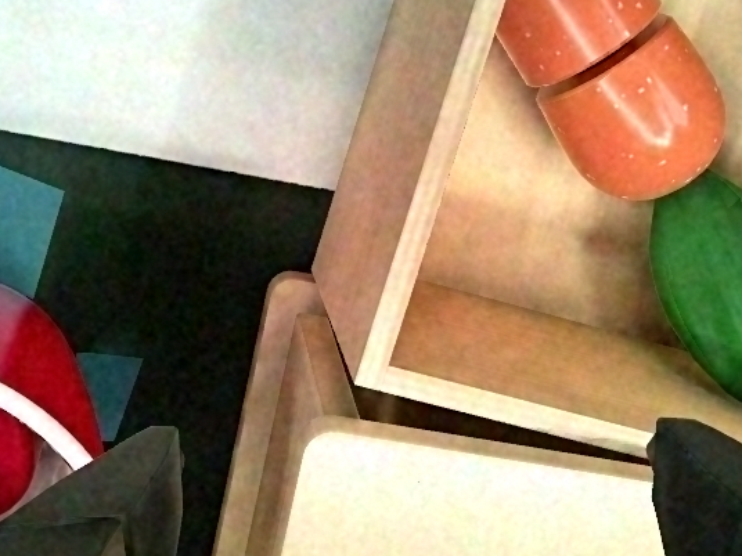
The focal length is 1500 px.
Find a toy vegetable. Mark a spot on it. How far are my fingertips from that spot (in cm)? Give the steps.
Where the fingertips would meet: at (415, 448), depth ≈ 19.8 cm
Toy vegetable: at (727, 262), depth ≈ 34.2 cm
Forward = object depth - fingertip depth = 34.2 - 19.8 = 14.4 cm
Right of the fingertips ≈ 7.8 cm
Down from the fingertips ≈ -2.2 cm
Total distance = √(forward² + right² + down²) = √(14.4² + 7.8² + (-2.2)²) = 16.5 cm
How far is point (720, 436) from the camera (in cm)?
18.2
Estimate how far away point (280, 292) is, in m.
0.375
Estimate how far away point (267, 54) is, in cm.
36.3
